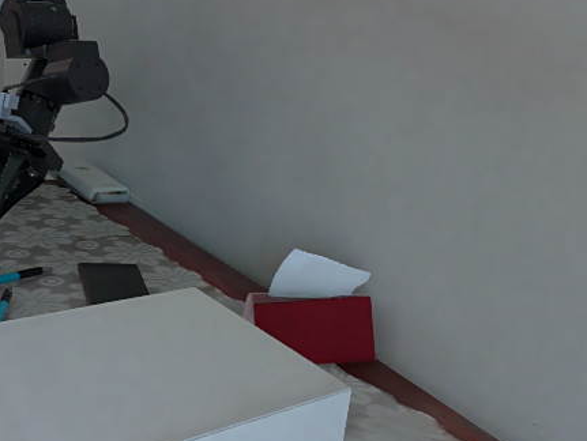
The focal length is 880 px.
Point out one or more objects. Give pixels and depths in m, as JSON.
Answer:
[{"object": "white rounded box", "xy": [85, 178], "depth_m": 1.412}]

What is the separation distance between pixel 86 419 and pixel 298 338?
0.40 metres

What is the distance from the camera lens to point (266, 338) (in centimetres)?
68.9

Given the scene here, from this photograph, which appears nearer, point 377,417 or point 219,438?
point 219,438

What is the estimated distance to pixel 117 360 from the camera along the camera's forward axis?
62.3 cm

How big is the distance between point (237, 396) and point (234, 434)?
0.120ft

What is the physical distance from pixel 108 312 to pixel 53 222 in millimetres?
607

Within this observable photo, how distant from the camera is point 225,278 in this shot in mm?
1147

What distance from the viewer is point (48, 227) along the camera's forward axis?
124.1cm

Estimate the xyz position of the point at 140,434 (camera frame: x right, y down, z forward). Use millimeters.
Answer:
(-94, 132, 534)

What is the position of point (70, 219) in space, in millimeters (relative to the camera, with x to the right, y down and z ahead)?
(-329, -1, 1287)

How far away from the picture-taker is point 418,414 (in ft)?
2.83

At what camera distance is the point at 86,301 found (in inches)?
39.74

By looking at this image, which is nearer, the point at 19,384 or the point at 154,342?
the point at 19,384

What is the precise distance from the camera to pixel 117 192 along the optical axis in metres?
1.38

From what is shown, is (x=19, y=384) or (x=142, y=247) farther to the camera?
(x=142, y=247)

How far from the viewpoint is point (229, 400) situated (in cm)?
58.8

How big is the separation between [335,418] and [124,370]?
0.506 feet
